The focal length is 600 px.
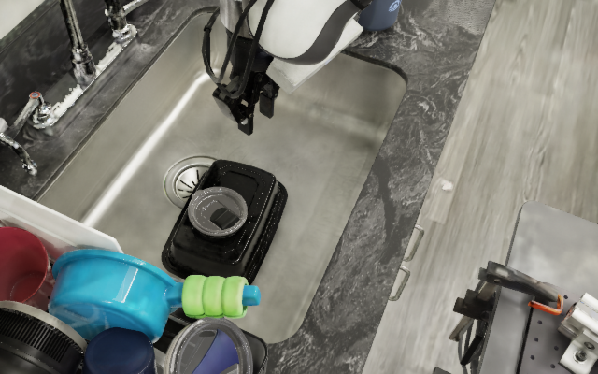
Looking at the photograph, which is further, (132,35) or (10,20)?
(132,35)

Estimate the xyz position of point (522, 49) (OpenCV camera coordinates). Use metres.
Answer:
(0.898, -0.553, 2.392)

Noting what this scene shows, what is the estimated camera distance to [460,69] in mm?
1001

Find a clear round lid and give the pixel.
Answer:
[225, 221]

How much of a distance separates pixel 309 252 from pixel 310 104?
310 millimetres

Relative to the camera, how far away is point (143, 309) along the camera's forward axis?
19.72 inches

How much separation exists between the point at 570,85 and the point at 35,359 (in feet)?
7.445

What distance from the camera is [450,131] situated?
6.900ft

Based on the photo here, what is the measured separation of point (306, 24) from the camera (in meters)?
0.512

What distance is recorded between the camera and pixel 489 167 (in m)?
2.018

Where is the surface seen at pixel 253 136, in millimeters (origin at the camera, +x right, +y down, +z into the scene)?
(-82, -90, 1073)

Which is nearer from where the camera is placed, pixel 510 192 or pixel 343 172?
pixel 343 172

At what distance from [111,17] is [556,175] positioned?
172.4cm

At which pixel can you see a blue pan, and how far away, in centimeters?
(92,292), 48.9 centimeters

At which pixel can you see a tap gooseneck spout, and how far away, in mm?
[73, 32], 832 mm

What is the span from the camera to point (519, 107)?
2.198m

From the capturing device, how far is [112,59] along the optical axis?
0.924m

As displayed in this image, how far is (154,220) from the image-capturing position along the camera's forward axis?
0.957 metres

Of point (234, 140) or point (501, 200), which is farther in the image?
point (501, 200)

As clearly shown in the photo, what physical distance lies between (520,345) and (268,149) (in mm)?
527
